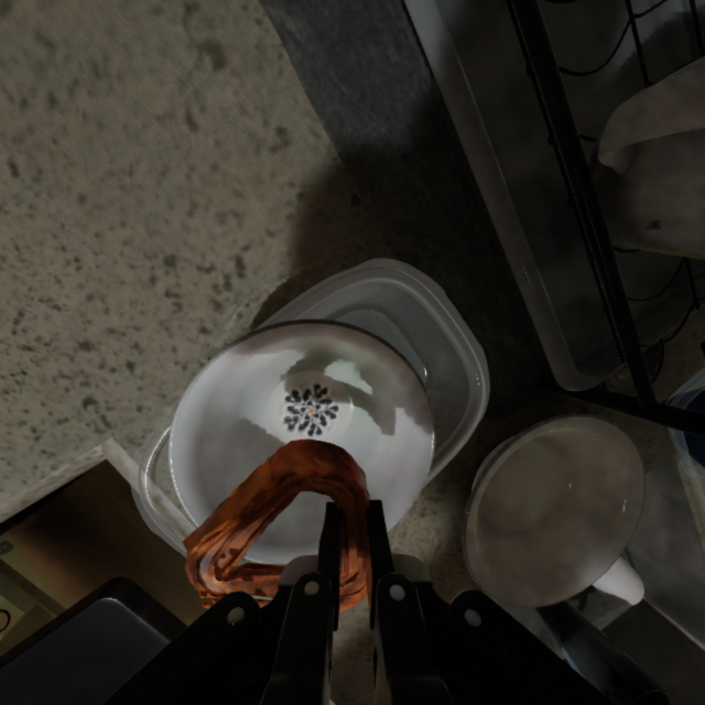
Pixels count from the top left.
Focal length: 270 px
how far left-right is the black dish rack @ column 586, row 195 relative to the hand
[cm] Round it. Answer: 12 cm right.
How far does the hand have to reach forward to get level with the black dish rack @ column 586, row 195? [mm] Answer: Approx. 42 mm.
